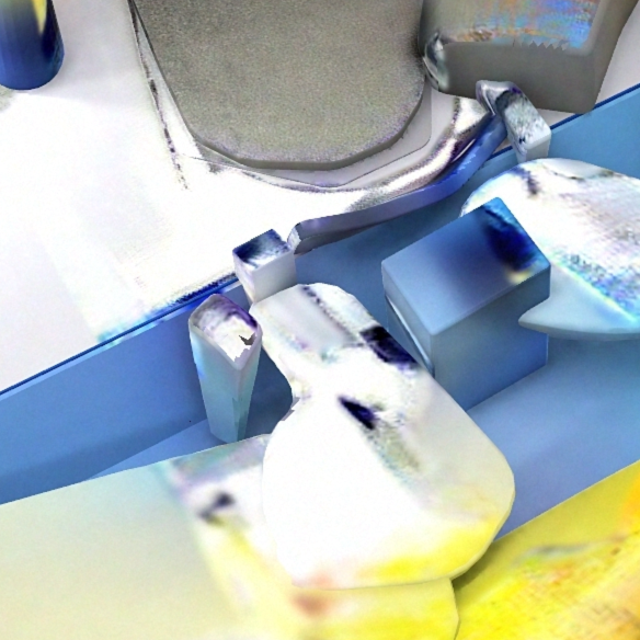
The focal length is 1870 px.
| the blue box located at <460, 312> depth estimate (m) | 1.22 |
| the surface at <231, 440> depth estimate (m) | 1.29 |
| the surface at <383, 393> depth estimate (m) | 1.22 |
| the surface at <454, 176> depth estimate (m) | 1.32 |
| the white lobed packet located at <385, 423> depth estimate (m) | 1.20 |
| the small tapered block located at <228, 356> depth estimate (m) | 1.21 |
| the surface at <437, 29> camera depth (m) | 1.35 |
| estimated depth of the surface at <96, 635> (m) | 1.11 |
